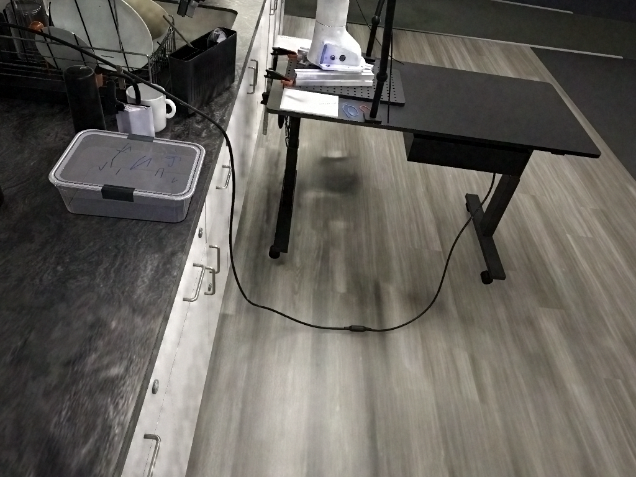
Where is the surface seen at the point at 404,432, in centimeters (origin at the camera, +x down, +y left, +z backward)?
(65.9, -29.2, -165.7)

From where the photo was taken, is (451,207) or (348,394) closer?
(348,394)

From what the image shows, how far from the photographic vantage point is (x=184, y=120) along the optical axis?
1297 millimetres

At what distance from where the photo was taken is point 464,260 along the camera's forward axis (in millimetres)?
2345

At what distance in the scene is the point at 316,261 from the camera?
86.75 inches

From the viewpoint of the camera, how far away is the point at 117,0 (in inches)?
43.90

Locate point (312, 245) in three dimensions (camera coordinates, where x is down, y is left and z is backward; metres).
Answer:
(0.030, 0.028, -2.278)

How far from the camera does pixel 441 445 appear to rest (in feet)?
5.390

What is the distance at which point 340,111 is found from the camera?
5.628 ft

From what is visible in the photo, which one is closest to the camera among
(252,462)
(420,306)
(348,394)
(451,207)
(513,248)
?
(252,462)

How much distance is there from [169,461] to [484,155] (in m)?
1.444

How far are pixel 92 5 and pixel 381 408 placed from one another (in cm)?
148.0

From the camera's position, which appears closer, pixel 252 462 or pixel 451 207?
pixel 252 462

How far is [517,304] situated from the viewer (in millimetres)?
2179

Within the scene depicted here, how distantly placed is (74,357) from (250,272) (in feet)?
4.420

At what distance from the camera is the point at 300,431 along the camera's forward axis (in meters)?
1.609

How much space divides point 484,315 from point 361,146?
133.1cm
